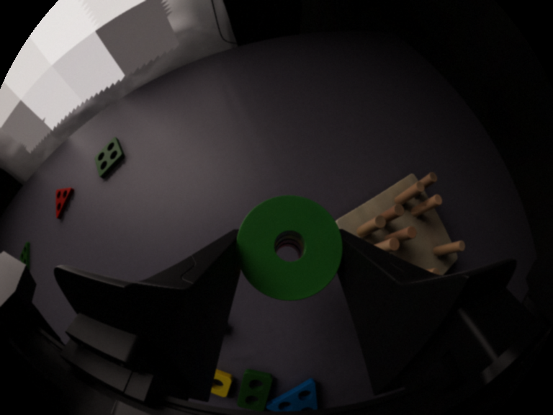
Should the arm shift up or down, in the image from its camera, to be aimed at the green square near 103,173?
up
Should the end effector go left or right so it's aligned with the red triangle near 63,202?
left
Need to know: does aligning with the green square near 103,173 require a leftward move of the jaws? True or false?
true
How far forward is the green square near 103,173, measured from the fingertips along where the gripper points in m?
0.111
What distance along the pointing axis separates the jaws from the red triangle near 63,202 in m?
0.089
